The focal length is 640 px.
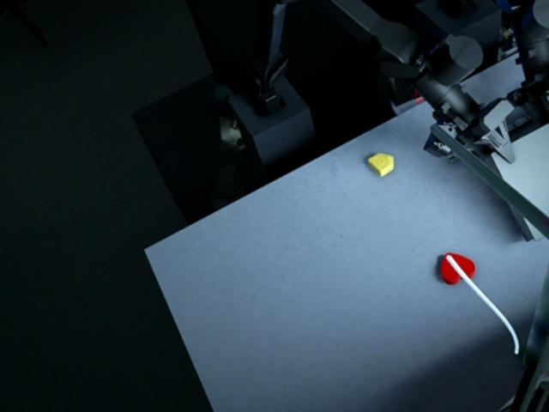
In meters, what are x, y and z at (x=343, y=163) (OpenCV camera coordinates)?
(0.139, -0.085, 1.286)

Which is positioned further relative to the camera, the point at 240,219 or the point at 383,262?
the point at 240,219

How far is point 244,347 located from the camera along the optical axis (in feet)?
3.606

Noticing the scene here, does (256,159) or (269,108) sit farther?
(256,159)

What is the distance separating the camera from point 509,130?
124.1 centimetres

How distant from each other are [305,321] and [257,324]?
3.35 inches

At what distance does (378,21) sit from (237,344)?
23.23 inches

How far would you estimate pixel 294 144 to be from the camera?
145.9cm

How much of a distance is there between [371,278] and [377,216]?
13.1 cm

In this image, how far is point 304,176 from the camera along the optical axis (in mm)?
1288

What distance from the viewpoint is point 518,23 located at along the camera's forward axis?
1.065 meters

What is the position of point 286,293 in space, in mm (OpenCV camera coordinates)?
(21, 155, 1143)

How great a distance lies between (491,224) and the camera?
1.135 metres

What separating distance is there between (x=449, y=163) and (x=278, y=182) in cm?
33.7

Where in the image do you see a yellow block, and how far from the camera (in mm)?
(385, 166), 1236 mm

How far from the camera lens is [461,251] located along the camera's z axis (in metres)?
1.118

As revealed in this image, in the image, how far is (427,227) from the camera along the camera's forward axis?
1.159m

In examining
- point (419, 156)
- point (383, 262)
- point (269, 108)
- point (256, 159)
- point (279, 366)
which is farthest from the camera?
point (256, 159)
